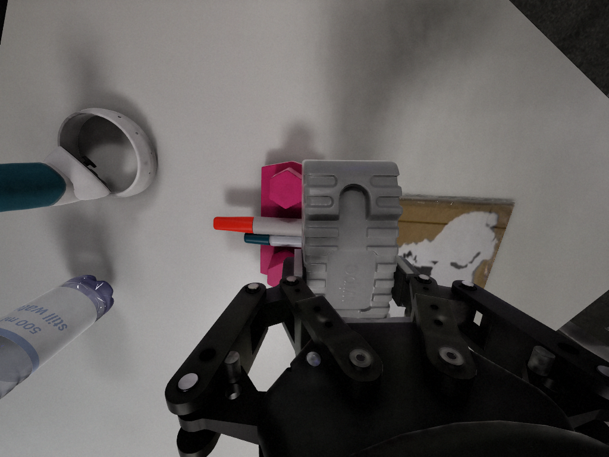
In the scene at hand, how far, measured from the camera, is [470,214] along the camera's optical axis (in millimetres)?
277

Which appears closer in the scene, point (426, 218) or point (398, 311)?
point (426, 218)

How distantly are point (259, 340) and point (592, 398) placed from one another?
11.7cm

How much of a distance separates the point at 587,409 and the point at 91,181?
33.9cm

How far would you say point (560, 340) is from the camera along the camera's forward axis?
8.1 centimetres

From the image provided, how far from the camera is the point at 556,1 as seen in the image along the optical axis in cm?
78.4

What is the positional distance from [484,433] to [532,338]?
75 mm

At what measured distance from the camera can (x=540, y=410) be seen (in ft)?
0.197

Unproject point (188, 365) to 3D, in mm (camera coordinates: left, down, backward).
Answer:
(36, 42, -71)

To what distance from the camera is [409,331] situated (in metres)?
0.086

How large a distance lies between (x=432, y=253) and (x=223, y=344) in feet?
0.942

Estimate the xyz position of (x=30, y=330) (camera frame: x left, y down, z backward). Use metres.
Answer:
(0.267, 0.099, -0.224)

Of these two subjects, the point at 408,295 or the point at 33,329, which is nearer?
the point at 408,295

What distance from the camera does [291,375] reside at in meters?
0.070

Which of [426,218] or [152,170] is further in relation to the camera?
[426,218]

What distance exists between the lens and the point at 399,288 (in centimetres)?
13.1

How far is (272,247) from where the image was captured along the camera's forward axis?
27.6 centimetres
